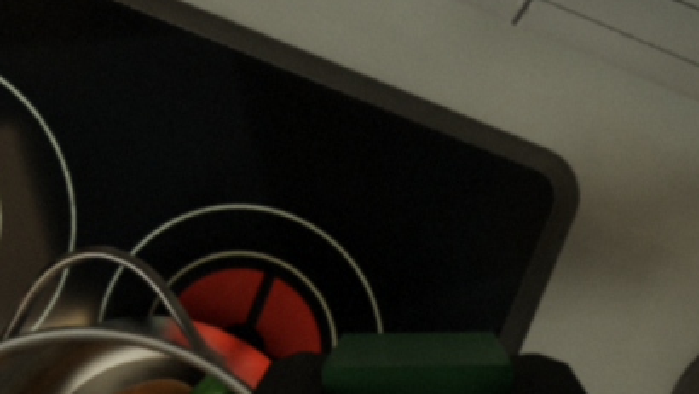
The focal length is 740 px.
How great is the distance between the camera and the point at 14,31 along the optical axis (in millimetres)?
240

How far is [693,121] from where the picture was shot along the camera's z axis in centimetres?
22.5

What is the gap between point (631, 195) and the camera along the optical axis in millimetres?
227

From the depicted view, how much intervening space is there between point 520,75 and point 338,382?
130mm

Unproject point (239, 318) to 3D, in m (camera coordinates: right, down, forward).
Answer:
(-0.035, 0.038, 0.236)

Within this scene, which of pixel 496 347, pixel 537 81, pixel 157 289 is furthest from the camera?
pixel 537 81

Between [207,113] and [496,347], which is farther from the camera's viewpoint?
[207,113]

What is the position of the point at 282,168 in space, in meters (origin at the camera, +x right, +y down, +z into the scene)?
(-0.021, -0.009, 0.234)

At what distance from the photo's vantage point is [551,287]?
0.23 m

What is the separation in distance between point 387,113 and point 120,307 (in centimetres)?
10.4

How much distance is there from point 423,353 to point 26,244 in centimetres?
14.9

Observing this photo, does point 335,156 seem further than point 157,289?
Yes

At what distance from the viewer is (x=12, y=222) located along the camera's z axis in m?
0.24

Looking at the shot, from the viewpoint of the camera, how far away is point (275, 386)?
0.14 metres

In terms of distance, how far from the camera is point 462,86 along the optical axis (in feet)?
0.76

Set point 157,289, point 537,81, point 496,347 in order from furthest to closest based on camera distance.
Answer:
point 537,81 → point 157,289 → point 496,347

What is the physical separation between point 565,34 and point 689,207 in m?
0.07

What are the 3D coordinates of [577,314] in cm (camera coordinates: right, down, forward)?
(7.3, 3.8, 23.0)

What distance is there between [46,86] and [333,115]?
0.292 ft

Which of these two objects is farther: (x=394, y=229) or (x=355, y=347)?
(x=394, y=229)

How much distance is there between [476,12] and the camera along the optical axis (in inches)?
9.08

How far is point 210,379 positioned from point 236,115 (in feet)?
0.27

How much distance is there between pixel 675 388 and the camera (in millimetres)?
226
